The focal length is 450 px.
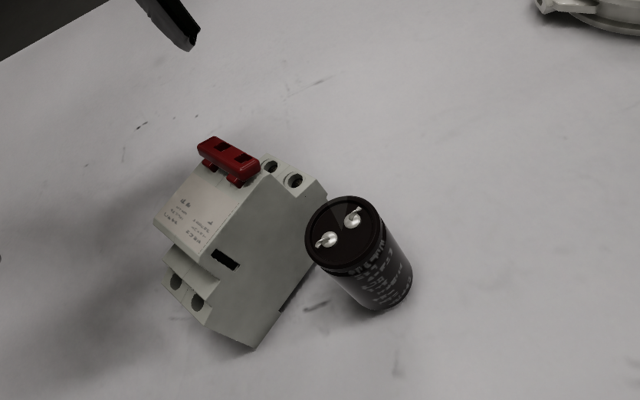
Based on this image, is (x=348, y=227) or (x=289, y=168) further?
(x=289, y=168)

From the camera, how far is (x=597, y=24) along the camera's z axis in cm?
20.9

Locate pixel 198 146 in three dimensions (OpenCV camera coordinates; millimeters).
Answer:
(-46, -20, 174)

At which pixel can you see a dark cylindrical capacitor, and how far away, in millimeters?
(379, 260), 154 millimeters

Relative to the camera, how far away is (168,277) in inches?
7.42

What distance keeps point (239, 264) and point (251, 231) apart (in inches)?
0.56

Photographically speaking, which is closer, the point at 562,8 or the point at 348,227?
the point at 348,227

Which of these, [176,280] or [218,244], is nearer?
[218,244]

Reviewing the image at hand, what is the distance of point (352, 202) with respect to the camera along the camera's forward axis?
6.29 inches

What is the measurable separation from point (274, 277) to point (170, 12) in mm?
108

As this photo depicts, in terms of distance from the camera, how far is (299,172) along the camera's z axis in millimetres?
189

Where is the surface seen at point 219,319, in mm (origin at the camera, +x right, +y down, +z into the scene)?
(-39, 47, 176)

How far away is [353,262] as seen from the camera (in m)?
0.147

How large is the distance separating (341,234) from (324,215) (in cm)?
1.1

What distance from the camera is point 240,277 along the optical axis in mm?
175

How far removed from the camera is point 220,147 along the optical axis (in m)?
0.174

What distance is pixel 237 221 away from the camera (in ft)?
0.531

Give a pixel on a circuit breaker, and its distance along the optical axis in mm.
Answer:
(255, 227), 170 mm

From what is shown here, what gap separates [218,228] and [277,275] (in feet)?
0.141
